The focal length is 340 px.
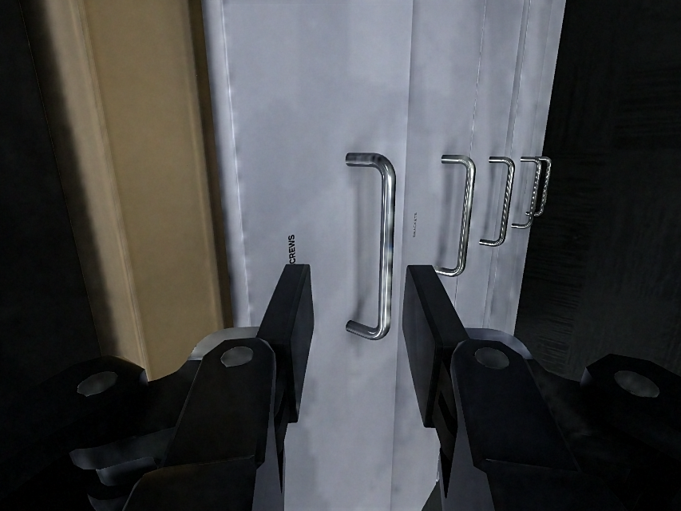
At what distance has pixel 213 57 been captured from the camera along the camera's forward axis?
0.13 metres

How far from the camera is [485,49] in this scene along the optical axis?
0.33 m

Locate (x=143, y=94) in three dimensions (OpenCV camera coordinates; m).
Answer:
(-0.061, -0.050, 0.108)

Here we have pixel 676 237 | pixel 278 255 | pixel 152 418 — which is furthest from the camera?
pixel 676 237

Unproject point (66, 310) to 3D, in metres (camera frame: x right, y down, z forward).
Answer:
(-0.093, 0.019, 0.120)

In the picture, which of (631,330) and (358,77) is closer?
(358,77)

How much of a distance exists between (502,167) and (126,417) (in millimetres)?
493

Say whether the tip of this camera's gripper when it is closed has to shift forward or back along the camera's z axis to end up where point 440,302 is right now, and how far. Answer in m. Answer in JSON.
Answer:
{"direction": "back", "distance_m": 0.026}

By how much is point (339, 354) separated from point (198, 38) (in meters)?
0.17

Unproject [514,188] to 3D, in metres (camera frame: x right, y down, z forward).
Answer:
(0.260, -0.099, 0.503)

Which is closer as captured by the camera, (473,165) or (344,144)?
(344,144)

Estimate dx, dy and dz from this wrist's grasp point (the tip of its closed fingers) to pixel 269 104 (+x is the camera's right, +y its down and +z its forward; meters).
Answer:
(-0.034, -0.073, 0.039)

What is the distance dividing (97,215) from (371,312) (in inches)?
6.45

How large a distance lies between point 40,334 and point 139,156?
67mm

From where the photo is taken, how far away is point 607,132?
66.7cm

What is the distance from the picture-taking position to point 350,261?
204 millimetres

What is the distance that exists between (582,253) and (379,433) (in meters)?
0.70

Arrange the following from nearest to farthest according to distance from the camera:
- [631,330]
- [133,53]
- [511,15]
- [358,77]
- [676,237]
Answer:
[133,53]
[358,77]
[511,15]
[676,237]
[631,330]

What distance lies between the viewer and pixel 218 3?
12.0 cm

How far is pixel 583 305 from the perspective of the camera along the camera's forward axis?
0.76m

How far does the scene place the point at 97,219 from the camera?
0.12 meters

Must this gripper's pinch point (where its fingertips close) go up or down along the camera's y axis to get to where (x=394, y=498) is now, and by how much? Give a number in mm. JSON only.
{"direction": "down", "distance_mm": 237}

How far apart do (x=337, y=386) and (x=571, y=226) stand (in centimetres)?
74.7

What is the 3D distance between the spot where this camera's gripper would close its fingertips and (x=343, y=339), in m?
0.12

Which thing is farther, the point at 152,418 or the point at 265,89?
the point at 265,89

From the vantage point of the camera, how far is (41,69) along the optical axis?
4.88 inches

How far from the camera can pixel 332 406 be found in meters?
0.22
